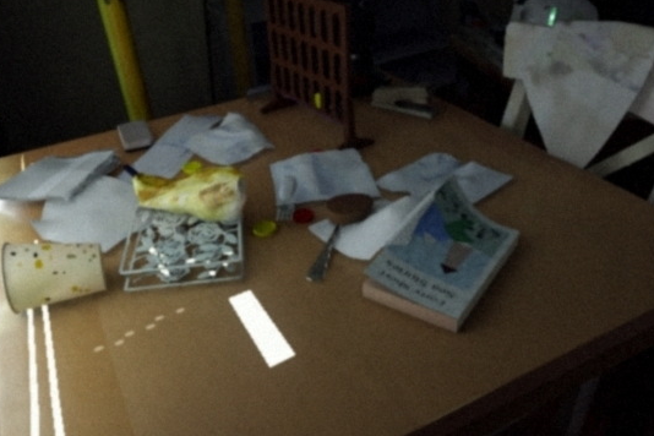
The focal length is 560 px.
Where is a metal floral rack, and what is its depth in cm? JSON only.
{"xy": [141, 214], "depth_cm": 83.0}
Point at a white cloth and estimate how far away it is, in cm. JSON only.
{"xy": [583, 116], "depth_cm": 90.4}
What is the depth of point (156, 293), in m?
0.728
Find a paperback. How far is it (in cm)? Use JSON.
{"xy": [446, 250], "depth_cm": 71.1}
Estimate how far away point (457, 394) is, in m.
0.567
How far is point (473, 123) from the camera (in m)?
1.074
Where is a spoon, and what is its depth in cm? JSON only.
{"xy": [320, 266], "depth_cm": 74.3}
